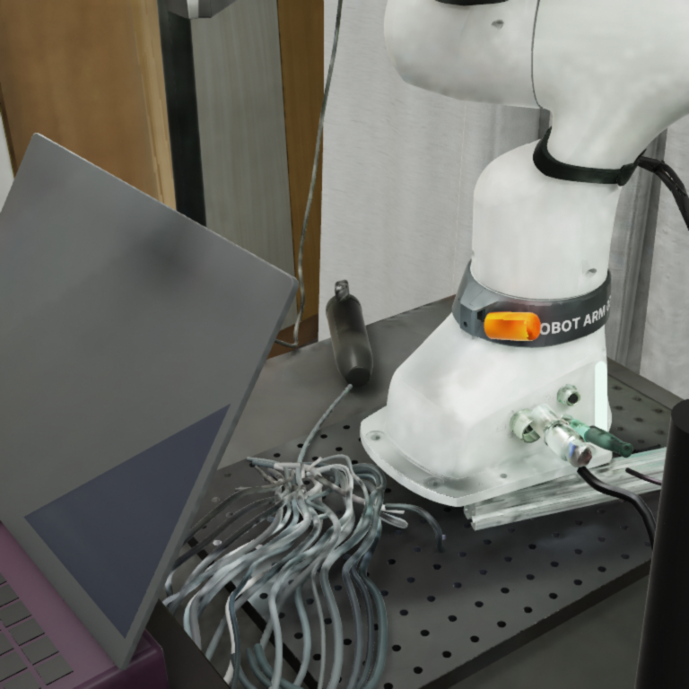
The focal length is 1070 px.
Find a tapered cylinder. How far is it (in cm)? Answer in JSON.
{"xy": [348, 324], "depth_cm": 113.6}
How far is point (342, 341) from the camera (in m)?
1.112
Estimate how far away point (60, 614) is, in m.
0.637
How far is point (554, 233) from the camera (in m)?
0.805
